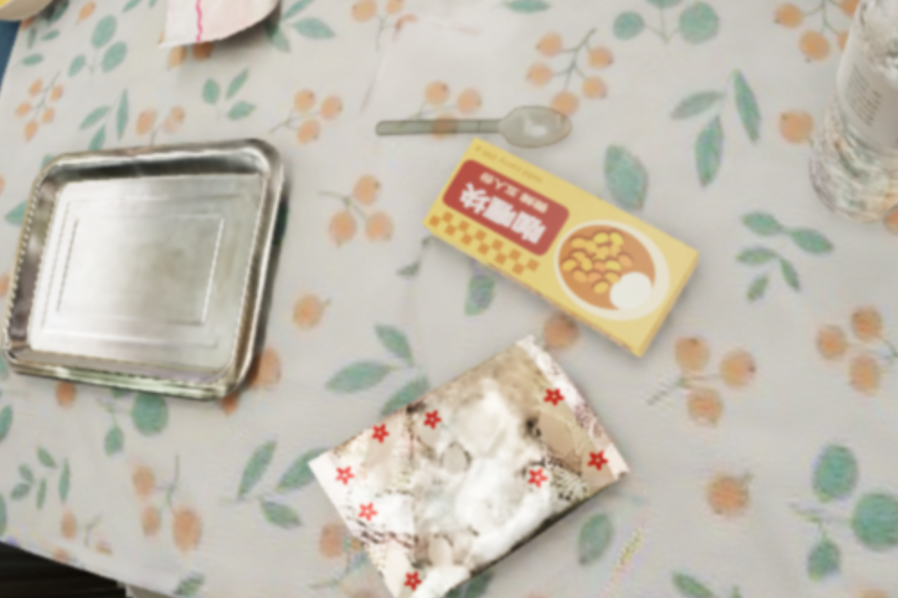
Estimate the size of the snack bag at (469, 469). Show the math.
True size ≈ 14.8 cm
Edges: (358, 541), (581, 397)
Apparent size = √((581 - 358)² + (541 - 397)²) = 265 px
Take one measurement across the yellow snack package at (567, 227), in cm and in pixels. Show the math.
True size ≈ 6.6 cm
Edges: (531, 291), (589, 192)
Apparent size = √((589 - 531)² + (291 - 192)²) = 115 px
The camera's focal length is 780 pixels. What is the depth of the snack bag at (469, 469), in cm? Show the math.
Distance from the camera = focal length × true size / apparent size = 780 × 14.8 / 265 = 43.6 cm
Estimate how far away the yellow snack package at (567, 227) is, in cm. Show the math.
Distance from the camera = focal length × true size / apparent size = 780 × 6.6 / 115 = 44.8 cm
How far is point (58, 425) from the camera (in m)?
0.558
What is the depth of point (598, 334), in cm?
44.4
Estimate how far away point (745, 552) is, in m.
0.403
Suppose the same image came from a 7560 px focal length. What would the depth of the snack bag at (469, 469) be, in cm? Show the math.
Distance from the camera = focal length × true size / apparent size = 7560 × 14.8 / 265 = 422.2 cm
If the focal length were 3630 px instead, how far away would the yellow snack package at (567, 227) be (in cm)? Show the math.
Distance from the camera = focal length × true size / apparent size = 3630 × 6.6 / 115 = 208.3 cm
